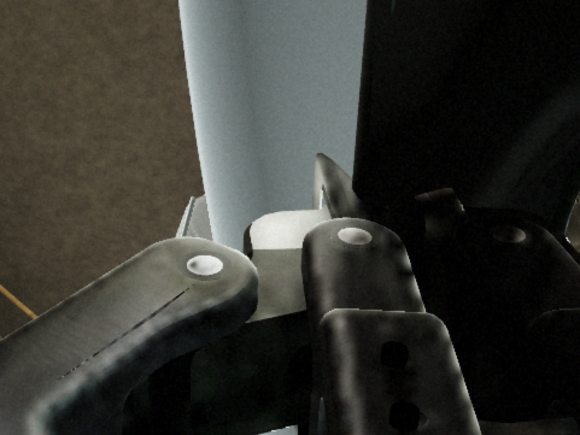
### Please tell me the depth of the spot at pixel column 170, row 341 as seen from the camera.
109 mm.

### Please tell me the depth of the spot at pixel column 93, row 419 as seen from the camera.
101 mm.

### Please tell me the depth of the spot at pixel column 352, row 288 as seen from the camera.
114 mm.

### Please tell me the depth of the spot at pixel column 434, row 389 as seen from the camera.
93 mm.

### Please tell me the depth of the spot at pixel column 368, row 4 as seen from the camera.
130 mm.

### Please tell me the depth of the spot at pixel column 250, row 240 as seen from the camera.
135 mm.

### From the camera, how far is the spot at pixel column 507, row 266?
About 120 mm.

